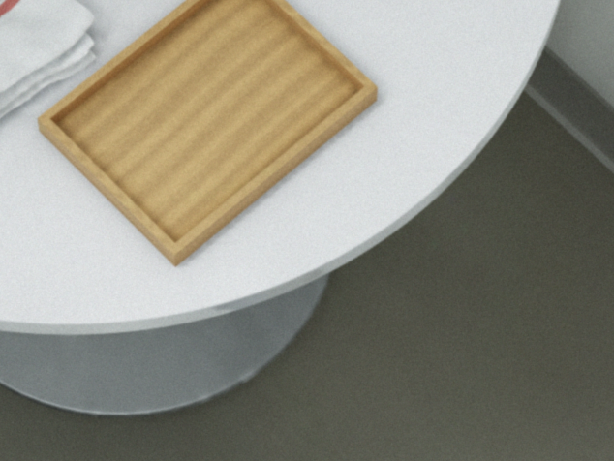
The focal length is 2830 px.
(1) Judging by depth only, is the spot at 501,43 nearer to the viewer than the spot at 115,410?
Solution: yes
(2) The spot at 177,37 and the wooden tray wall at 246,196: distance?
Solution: 0.6 ft
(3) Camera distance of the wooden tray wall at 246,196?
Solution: 8.0 ft
